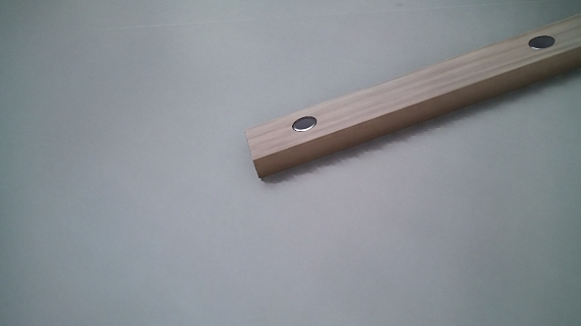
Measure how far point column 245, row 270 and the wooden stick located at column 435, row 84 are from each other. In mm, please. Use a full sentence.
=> A straight line from point column 245, row 270 to the wooden stick located at column 435, row 84 would be 79 mm long.
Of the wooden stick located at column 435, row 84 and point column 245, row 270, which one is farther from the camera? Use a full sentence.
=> Comparing point column 245, row 270 with the wooden stick located at column 435, row 84, the object at greater depth is the wooden stick located at column 435, row 84.
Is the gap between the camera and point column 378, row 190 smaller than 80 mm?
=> no
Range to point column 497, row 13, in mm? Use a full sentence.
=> Point column 497, row 13 appears at a camera distance of 256 mm.
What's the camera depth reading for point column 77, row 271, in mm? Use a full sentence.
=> Seen from the camera, point column 77, row 271 lies at a depth of 204 mm.
